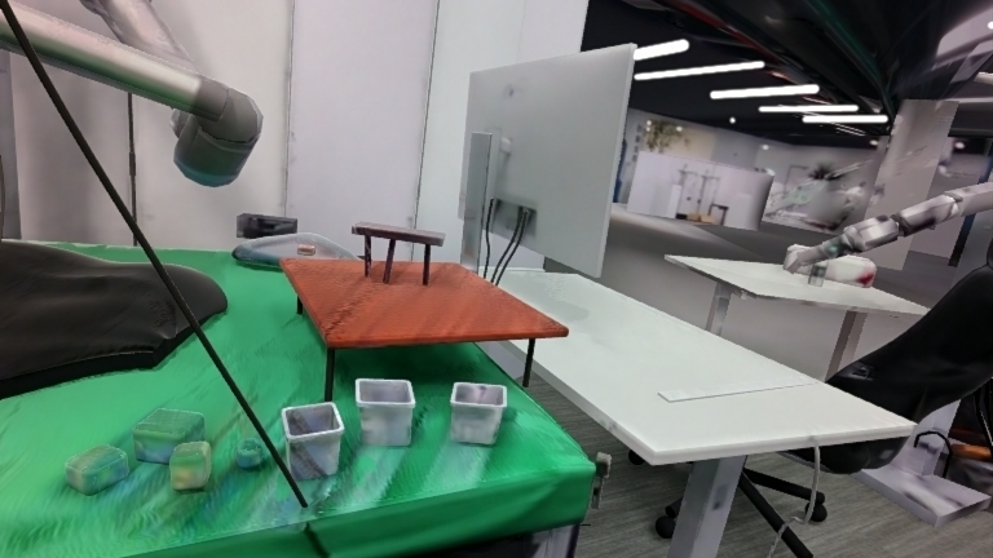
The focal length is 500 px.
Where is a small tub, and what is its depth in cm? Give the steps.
Location: (479, 411)
Edges: (475, 442), (480, 383)
Apparent size = √((480 − 475)² + (442 − 383)²) = 59 px
Physical size ≈ 6.0 cm
Depth = focal length × physical size ÷ apparent size = 500 × 6.0 ÷ 59 = 50.8 cm
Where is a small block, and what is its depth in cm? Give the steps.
Location: (193, 461)
Edges: (190, 443), (190, 490)
Apparent size = 490 − 443 = 47 px
Physical size ≈ 3.4 cm
Depth = focal length × physical size ÷ apparent size = 500 × 3.4 ÷ 47 = 36.2 cm
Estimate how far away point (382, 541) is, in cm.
41.0
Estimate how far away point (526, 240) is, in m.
1.02
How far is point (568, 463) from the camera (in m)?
0.50
